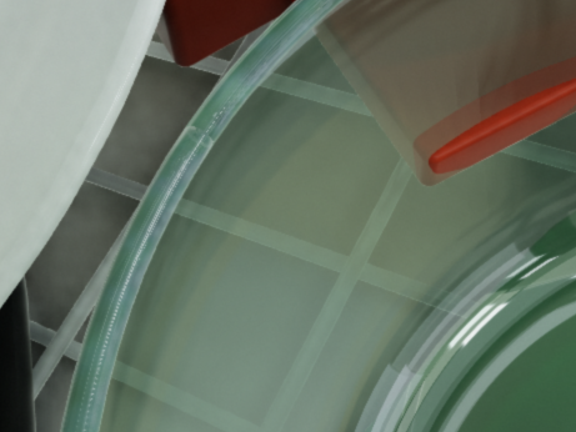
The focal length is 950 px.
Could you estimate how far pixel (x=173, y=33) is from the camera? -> 133 mm
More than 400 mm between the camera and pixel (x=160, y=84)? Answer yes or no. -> No
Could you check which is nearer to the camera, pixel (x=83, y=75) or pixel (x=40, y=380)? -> Pixel (x=83, y=75)
